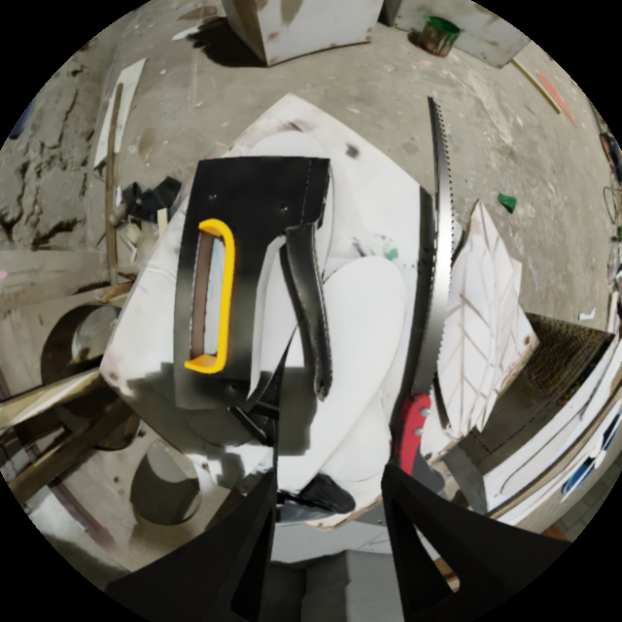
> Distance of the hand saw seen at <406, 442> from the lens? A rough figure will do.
around 0.16 meters
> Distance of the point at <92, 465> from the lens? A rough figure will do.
around 0.24 meters
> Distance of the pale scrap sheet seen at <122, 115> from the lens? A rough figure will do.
around 0.38 meters
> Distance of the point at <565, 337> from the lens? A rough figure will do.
around 0.24 meters
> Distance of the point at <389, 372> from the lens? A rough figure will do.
around 0.16 meters
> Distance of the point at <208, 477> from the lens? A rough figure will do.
around 0.48 meters
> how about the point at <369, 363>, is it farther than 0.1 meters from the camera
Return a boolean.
true
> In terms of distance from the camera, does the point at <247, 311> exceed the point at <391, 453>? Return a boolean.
false
